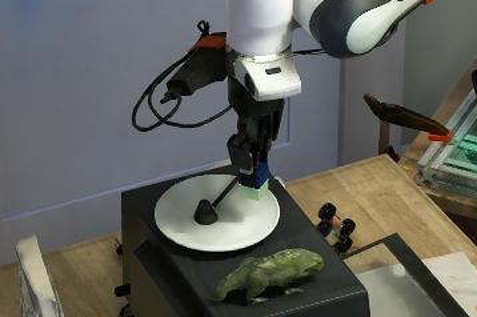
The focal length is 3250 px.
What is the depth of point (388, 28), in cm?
432.6
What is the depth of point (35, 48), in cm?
586.7
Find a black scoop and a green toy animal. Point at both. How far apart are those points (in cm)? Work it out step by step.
Black scoop: pixel (208, 213), depth ≈ 451.3 cm
Green toy animal: pixel (289, 272), depth ≈ 437.9 cm
Offset across the image ≈ 13.5 cm
Depth offset = 451.3 - 437.9 = 13.4 cm
Straight-line distance = √(offset across the image² + depth offset²) = √(13.5² + 13.4²) = 19.0 cm
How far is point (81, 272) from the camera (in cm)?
478.3
